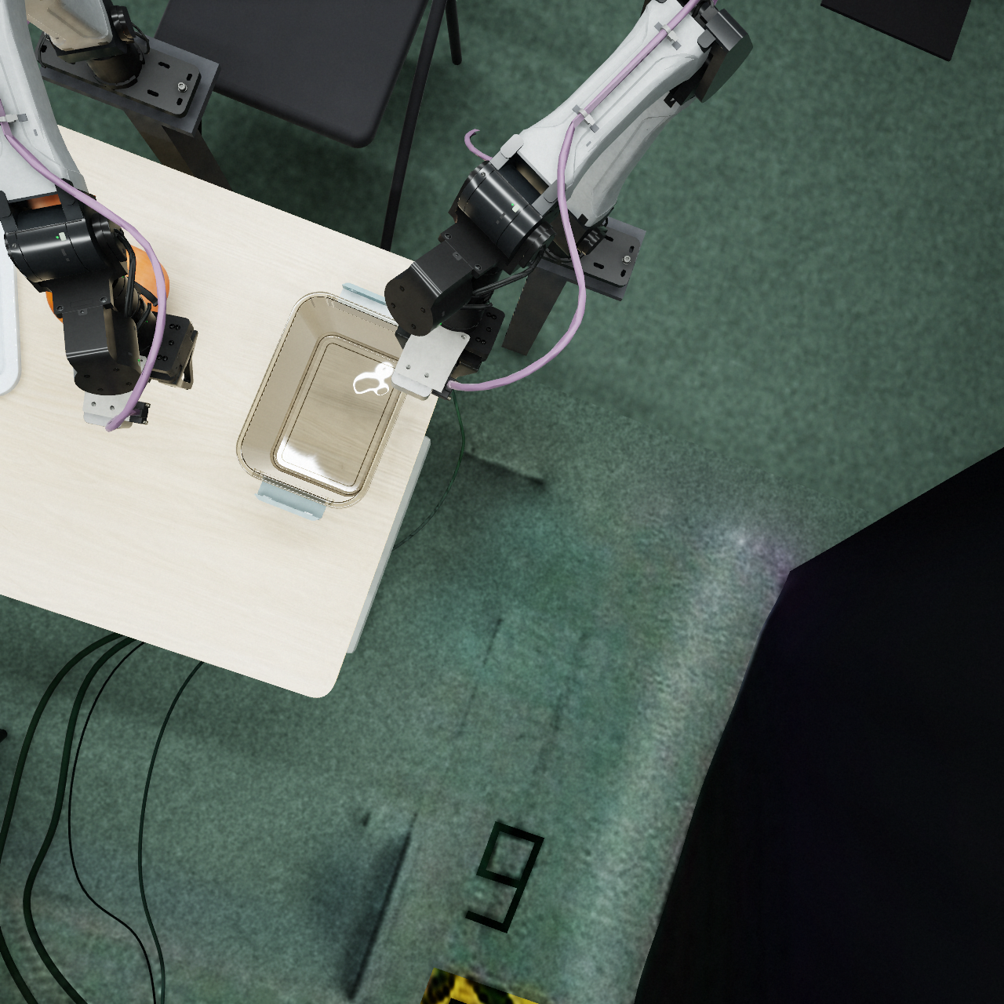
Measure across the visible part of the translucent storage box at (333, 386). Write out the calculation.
True size ~ 28.6 cm
Edges: (284, 509), (372, 292)
Apparent size = sqrt((372 - 284)**2 + (509 - 292)**2) = 234 px
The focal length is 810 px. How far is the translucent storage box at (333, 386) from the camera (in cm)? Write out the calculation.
Depth = focal length * true size / apparent size = 810 * 28.6 / 234 = 99.0 cm
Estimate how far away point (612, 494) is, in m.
1.720
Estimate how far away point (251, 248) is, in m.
1.089
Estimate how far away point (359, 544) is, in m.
1.087
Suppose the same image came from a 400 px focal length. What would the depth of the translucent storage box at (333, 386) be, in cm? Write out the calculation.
Depth = focal length * true size / apparent size = 400 * 28.6 / 234 = 48.9 cm
